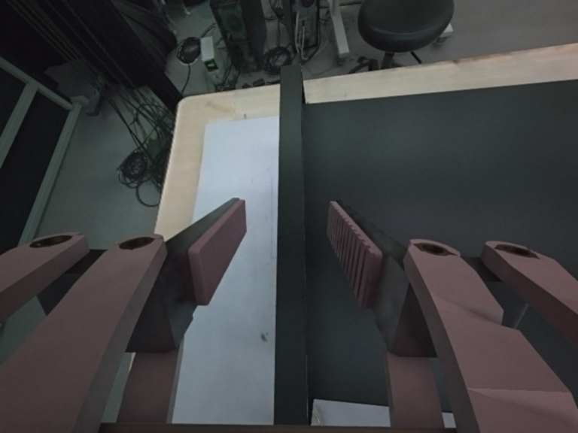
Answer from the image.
> Robot hand: nearer to pixel (576, 108) or to pixel (201, 419)?
It would be pixel (576, 108).
> Distance from the jaw tips to pixel (327, 146) along the approach axis?
Approximately 5.7 cm.
> Please check if the fingers are aligned to pixel (327, 146) within 2 cm.
No
